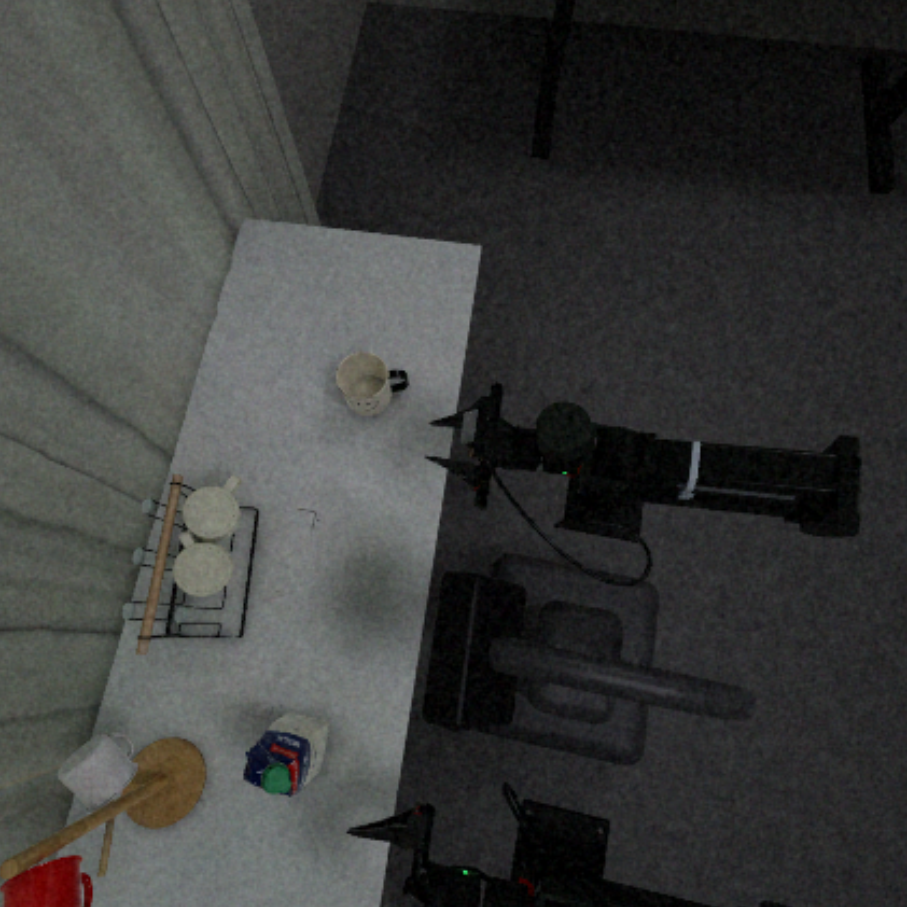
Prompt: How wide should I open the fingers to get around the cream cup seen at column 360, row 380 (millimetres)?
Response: Maybe 110mm.

